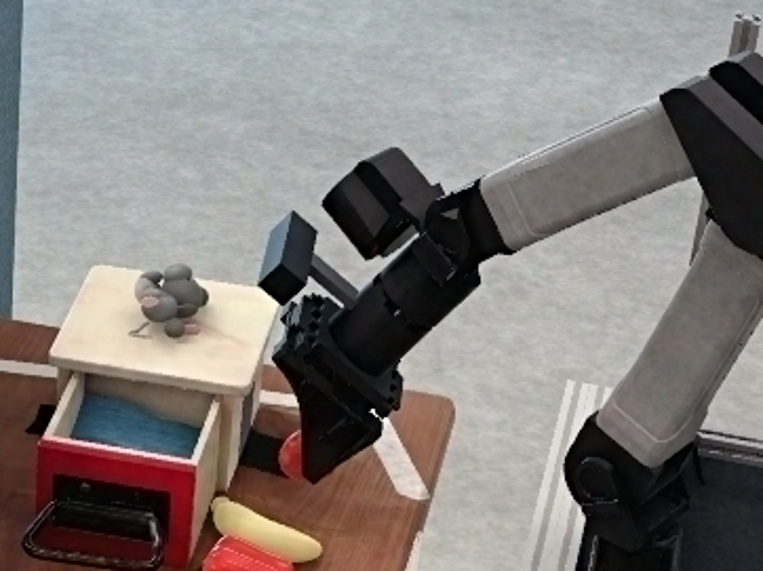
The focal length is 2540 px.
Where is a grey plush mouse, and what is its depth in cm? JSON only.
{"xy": [180, 300], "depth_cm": 193.5}
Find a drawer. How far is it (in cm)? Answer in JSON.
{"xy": [157, 529], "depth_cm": 181.3}
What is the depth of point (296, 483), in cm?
196.7
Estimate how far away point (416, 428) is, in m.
2.06
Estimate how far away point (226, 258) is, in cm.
365.3
